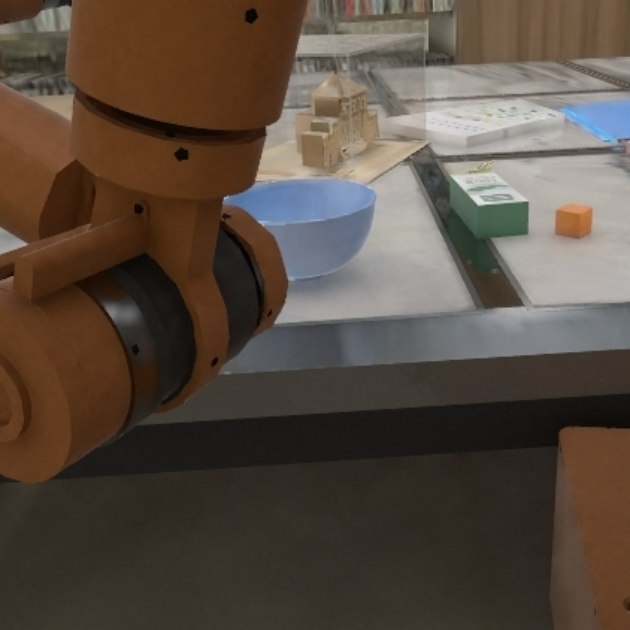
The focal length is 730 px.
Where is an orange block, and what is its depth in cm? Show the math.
Pixel: (581, 217)
Edge pixels: (555, 220), (592, 220)
Span in the image = 592 - 555 = 37 px
True span ≈ 4.0 cm
Depth = focal length · true span / span in the image = 730 · 4.0 / 37 = 78.9 cm
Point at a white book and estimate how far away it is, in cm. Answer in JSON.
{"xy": [490, 117], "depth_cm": 134.0}
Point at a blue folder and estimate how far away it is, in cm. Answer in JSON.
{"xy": [620, 126], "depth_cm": 126.3}
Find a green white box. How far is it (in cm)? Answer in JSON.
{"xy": [494, 196], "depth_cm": 80.3}
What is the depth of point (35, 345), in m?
0.25
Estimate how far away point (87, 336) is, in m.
0.26
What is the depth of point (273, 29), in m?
0.25
